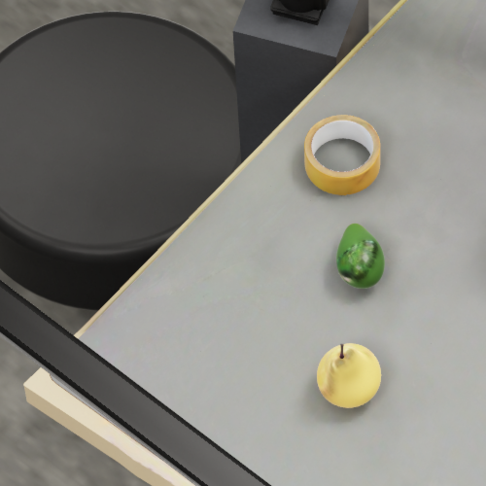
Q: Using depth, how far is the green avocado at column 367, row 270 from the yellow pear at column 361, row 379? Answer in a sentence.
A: distance from the green avocado at column 367, row 270 to the yellow pear at column 361, row 379 is roughly 0.16 m
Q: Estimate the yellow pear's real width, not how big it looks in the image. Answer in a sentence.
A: The width across the yellow pear works out to 0.08 m.
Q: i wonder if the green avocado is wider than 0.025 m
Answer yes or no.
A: yes
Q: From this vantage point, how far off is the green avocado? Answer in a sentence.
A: In this image, the depth of the green avocado is roughly 3.80 m.
